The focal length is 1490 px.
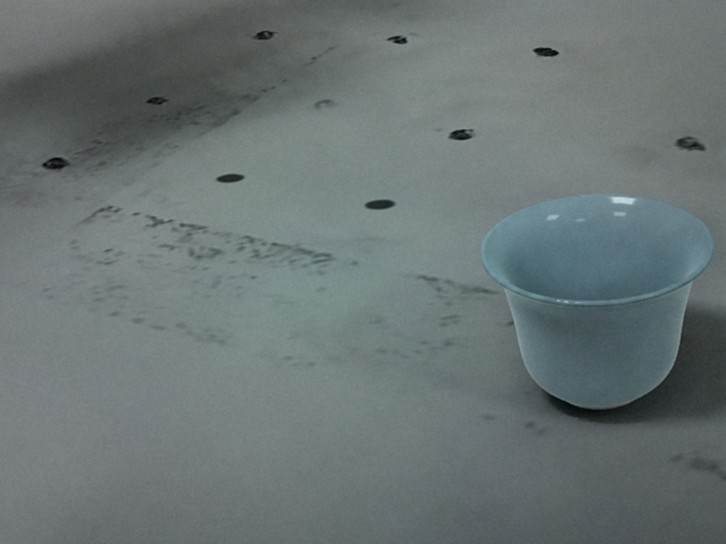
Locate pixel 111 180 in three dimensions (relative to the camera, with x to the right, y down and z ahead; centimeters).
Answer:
(-9.2, -3.3, 54.2)

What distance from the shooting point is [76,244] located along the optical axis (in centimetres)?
49.9

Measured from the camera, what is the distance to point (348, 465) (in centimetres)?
37.0

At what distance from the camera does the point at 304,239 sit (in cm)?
48.2

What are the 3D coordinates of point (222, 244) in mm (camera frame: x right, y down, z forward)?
(-46, -9, 486)

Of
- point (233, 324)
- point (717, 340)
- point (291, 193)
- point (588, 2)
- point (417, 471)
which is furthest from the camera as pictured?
point (588, 2)

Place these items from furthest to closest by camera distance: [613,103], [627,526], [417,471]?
[613,103]
[417,471]
[627,526]

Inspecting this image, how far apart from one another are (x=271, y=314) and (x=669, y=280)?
0.123 m

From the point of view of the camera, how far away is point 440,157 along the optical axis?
52.6cm

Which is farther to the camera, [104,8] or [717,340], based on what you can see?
[104,8]

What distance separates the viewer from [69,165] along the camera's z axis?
559 mm

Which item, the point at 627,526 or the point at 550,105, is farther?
the point at 550,105

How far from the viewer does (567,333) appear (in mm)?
354

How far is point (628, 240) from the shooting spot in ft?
1.263

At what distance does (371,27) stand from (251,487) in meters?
0.334

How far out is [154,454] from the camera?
0.384m

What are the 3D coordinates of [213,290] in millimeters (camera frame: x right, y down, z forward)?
(-46, 6, 459)

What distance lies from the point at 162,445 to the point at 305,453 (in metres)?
0.039

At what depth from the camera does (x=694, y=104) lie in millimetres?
541

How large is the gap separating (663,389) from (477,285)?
0.255 ft

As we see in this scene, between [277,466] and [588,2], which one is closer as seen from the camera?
[277,466]

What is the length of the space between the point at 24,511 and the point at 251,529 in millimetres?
60

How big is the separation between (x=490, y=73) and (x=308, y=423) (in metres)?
0.245
